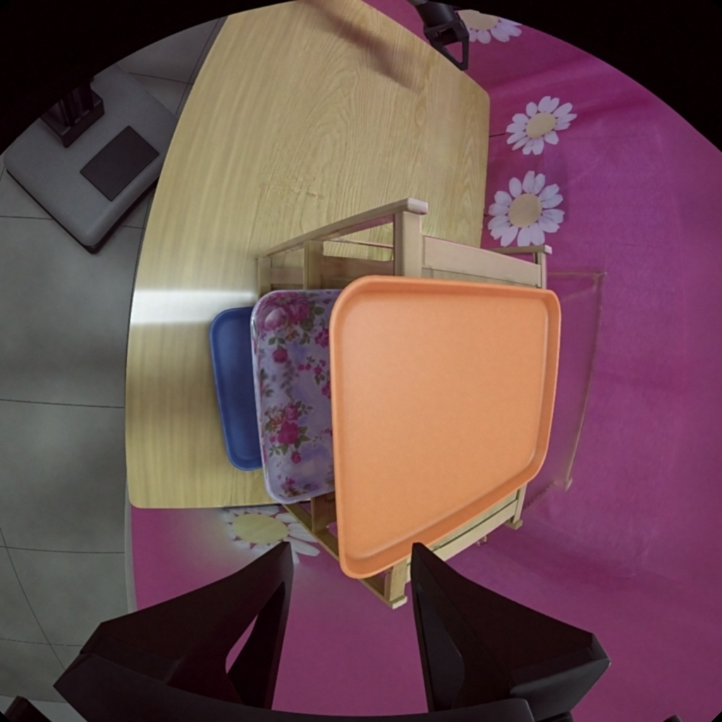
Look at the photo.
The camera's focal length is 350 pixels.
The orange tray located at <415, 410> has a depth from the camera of 0.25m.
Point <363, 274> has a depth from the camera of 0.38m.
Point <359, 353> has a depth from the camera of 0.22m.
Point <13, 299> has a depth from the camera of 0.70m.
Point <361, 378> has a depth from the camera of 0.22m.
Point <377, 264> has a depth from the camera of 0.39m.
